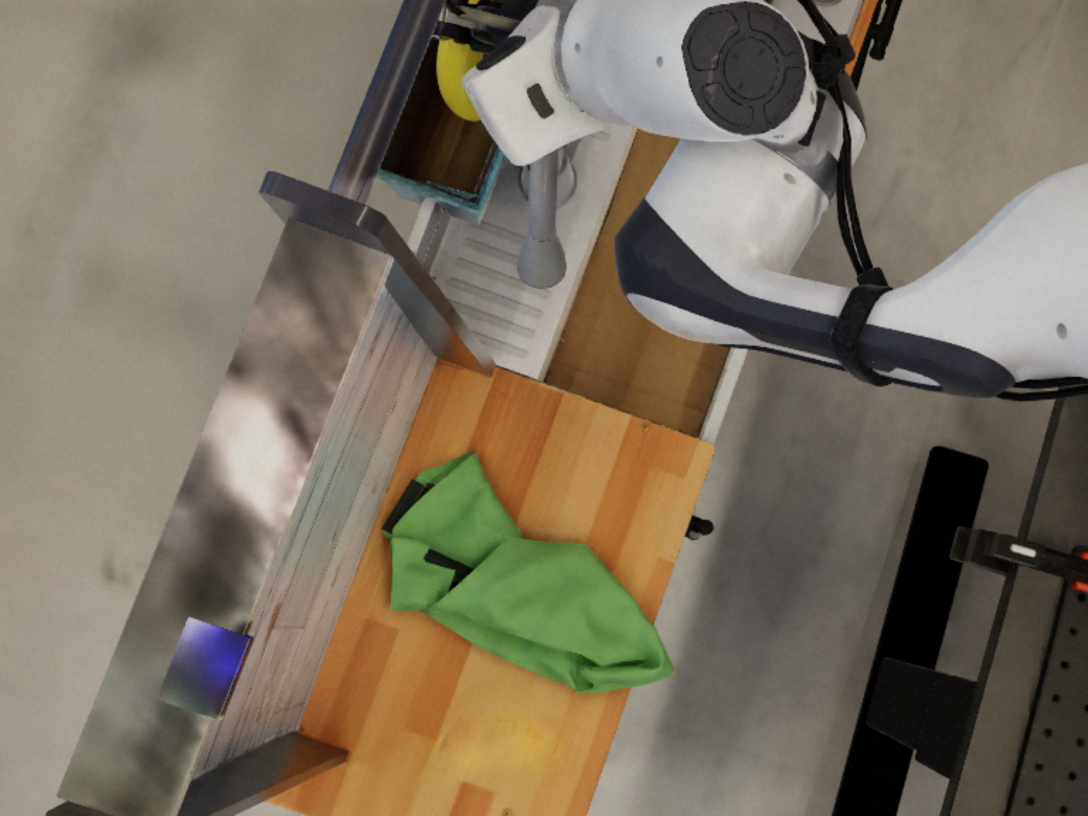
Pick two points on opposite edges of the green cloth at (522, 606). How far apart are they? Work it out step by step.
Real span: about 23.8 cm
Edges: (398, 502), (619, 688)
Span in pixels = sqrt((619 - 398)^2 + (688 - 502)^2) = 289 px
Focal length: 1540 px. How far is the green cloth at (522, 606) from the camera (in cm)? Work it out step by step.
Depth = focal length * real span / span in pixels = 1540 * 23.8 / 289 = 126.8 cm
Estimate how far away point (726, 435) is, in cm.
187.8
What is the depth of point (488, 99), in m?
0.894
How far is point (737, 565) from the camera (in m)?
1.862
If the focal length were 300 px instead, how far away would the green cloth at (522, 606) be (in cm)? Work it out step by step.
Depth = focal length * real span / span in pixels = 300 * 23.8 / 289 = 24.7 cm
